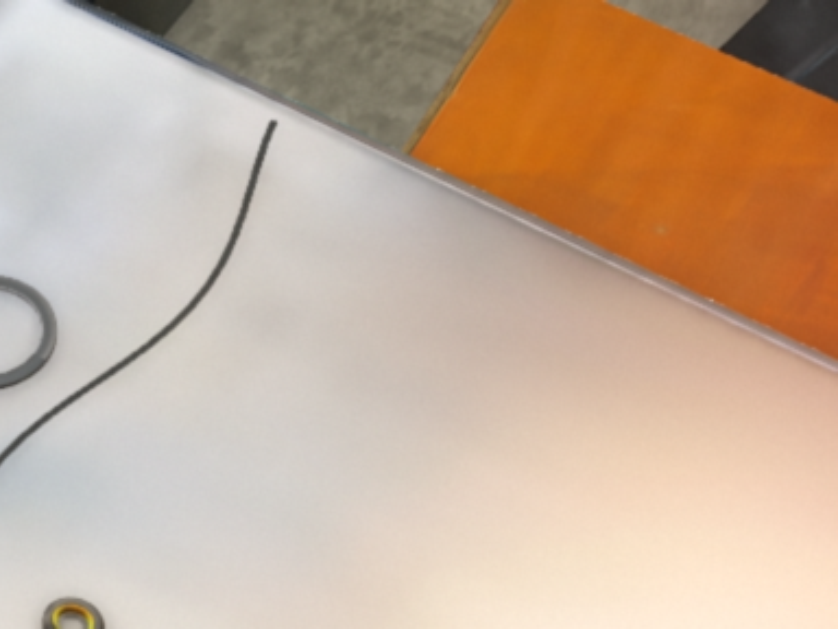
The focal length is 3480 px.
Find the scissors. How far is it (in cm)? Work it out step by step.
Position in the image: (49, 614)
Opposite edges: (43, 612), (99, 612)
Span in the image = 99 - 43 = 56 px
Physical span ≈ 3.7 cm
Depth = focal length · physical span / span in the image = 3480 · 3.7 / 56 = 229.9 cm
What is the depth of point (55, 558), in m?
2.30
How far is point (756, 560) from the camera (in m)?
2.31
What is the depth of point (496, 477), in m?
2.35
